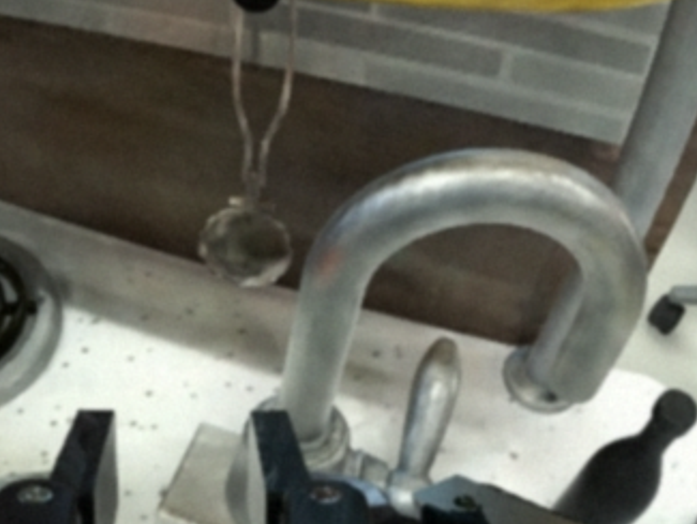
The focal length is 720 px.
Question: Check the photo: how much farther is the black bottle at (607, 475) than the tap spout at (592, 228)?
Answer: My estimate is 7.9 cm.

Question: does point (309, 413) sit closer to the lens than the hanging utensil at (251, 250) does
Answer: Yes

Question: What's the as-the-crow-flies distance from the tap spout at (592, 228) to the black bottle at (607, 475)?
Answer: Straight line: 12.3 cm.

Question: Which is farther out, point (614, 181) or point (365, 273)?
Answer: Point (614, 181) sits farther back.

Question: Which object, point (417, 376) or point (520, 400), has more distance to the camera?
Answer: My answer is point (520, 400).

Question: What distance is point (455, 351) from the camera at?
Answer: It's roughly 27.5 cm from the lens.

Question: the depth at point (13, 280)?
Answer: 34.2 cm.

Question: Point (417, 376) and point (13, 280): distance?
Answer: Roughly 21.2 cm in a straight line.

